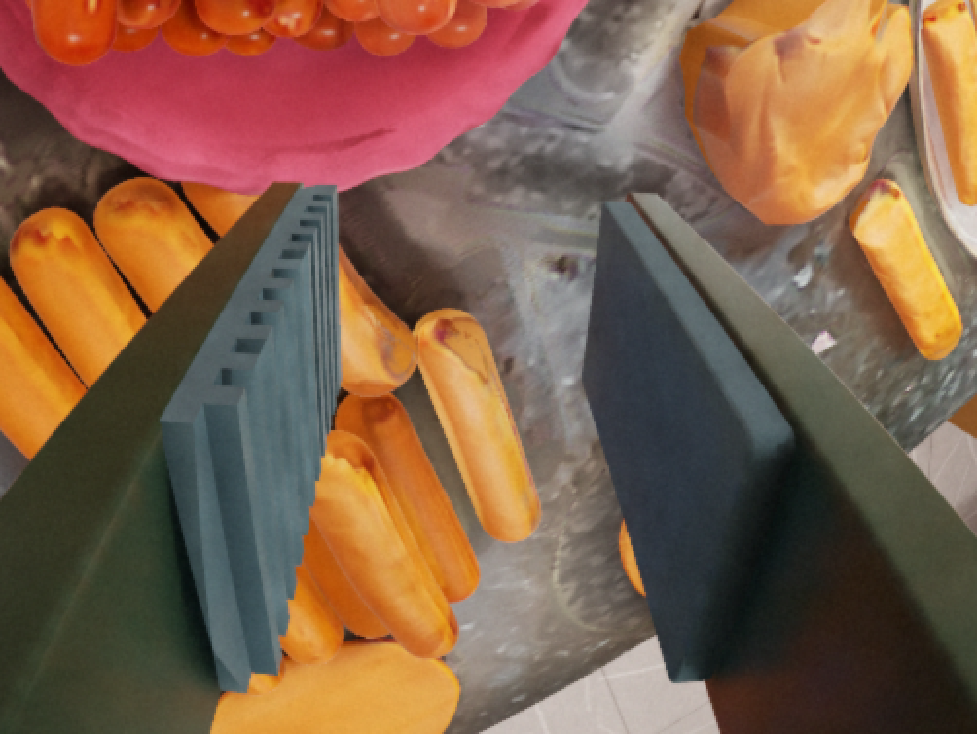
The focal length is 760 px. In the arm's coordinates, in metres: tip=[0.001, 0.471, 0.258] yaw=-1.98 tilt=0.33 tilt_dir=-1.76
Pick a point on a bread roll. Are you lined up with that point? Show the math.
Bread roll: pixel (49, 252)
Where the gripper would land: (278, 112)
Gap right in the picture ≈ -0.079 m
Gap up in the picture ≈ -0.040 m
Picture right, in the arm's axes = (cos(yaw), sin(yaw)) = (cos(-1.98), sin(-1.98)) = (-0.398, -0.917)
Picture up, in the arm's axes = (-sin(yaw), cos(yaw)) = (0.917, -0.398)
Move = gap right · picture right + gap up · picture up = -0.079 · (-0.398, -0.917) + (-0.040) · (0.917, -0.398) = (-0.005, 0.088) m
New position = tip + move = (0.001, 0.471) + (-0.005, 0.088) = (-0.004, 0.559) m
Length of the move = √((-0.005)² + 0.088²) = 0.088 m
Lined up (within 0.02 m)? 0.088 ≥ 0.02, so no
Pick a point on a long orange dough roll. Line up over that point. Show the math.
Long orange dough roll: pixel (880, 222)
Where the gripper would land: (278, 112)
Gap right in the picture ≈ 0.301 m
Gap up in the picture ≈ -0.049 m
Picture right, in the arm's axes = (cos(yaw), sin(yaw)) = (cos(-1.98), sin(-1.98)) = (-0.398, -0.917)
Picture up, in the arm's axes = (-sin(yaw), cos(yaw)) = (0.917, -0.398)
Move = gap right · picture right + gap up · picture up = 0.301 · (-0.398, -0.917) + (-0.049) · (0.917, -0.398) = (-0.165, -0.257) m
New position = tip + move = (0.001, 0.471) + (-0.165, -0.257) = (-0.164, 0.214) m
Length of the move = √((-0.165)² + (-0.257)²) = 0.305 m
Lined up already (within 0.02 m)? 0.305 ≥ 0.02, so no
